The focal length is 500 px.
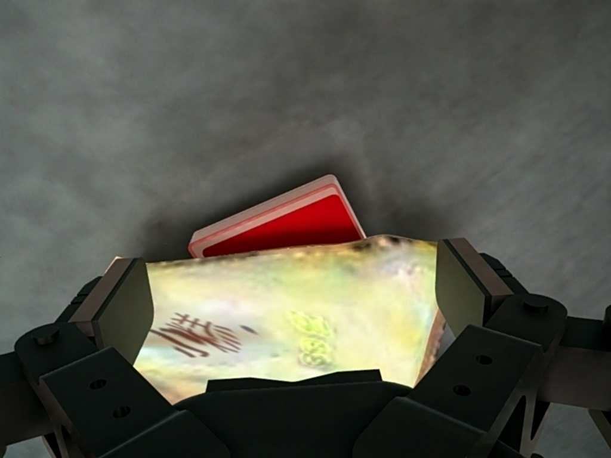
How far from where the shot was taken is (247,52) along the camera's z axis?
0.712 ft

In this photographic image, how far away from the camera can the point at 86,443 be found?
0.067 meters

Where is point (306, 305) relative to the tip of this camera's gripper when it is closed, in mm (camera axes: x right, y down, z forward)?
(4, 20, 56)

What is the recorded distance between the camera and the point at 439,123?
0.762ft

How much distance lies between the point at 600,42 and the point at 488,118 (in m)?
0.055

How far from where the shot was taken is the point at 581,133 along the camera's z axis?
0.235 meters

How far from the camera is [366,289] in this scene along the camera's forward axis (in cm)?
20.9

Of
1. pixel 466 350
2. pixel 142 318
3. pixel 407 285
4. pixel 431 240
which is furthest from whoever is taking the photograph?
pixel 431 240

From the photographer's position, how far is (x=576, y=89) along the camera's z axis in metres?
0.227

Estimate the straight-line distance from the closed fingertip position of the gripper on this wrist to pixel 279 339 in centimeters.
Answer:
6.9

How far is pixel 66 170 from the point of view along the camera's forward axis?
0.783ft

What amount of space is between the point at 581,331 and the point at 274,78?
0.164m

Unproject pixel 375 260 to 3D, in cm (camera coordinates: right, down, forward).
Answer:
(2.9, 1.3, 20.9)

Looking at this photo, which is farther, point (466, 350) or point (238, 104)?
point (238, 104)

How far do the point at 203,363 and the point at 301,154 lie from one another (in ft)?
0.346

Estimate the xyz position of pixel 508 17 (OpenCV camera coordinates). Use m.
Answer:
(0.087, -0.090, 0.213)

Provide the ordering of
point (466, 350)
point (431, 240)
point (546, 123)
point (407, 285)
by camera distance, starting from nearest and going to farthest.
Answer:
point (466, 350) → point (407, 285) → point (546, 123) → point (431, 240)

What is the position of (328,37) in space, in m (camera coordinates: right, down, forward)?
(0.010, -0.083, 0.215)

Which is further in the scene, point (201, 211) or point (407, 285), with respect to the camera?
point (201, 211)

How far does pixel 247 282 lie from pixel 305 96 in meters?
0.087

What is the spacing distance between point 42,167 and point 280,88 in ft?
0.393

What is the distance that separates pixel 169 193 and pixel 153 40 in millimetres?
70

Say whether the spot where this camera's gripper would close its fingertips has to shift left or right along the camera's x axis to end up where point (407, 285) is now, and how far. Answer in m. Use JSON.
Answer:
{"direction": "right", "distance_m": 0.047}

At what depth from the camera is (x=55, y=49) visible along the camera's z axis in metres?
0.215

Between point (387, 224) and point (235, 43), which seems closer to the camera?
point (235, 43)

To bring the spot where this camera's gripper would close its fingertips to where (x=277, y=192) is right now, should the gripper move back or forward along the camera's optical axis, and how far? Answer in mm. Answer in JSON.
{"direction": "forward", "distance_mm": 91}

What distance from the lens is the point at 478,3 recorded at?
0.210 meters
